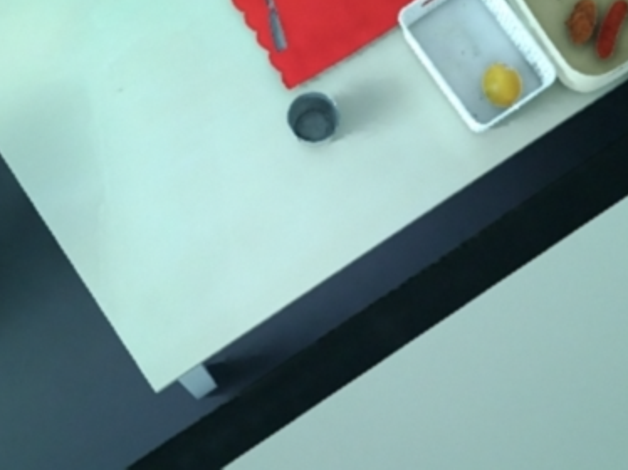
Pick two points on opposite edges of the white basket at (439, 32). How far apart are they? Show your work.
Actual size ≈ 15.6 cm
Edges: (433, 78), (517, 16)
Apparent size = √((517 − 433)² + (78 − 16)²) = 104 px
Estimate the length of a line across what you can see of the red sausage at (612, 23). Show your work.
Actual size ≈ 9.3 cm
Edges: (599, 57), (622, 0)
Apparent size = √((622 − 599)² + (57 − 0)²) = 61 px
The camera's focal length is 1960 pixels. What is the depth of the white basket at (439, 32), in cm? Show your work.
Distance from the camera = focal length × actual size / apparent size = 1960 × 15.6 / 104 = 294.0 cm
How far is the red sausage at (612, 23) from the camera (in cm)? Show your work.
Distance from the camera = focal length × actual size / apparent size = 1960 × 9.3 / 61 = 298.8 cm
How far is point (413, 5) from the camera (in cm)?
289.3
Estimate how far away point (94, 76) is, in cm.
296.4
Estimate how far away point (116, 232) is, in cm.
291.7
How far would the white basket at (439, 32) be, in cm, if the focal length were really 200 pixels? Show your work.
Distance from the camera = focal length × actual size / apparent size = 200 × 15.6 / 104 = 30.0 cm
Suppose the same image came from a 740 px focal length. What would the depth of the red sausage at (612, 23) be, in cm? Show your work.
Distance from the camera = focal length × actual size / apparent size = 740 × 9.3 / 61 = 112.8 cm
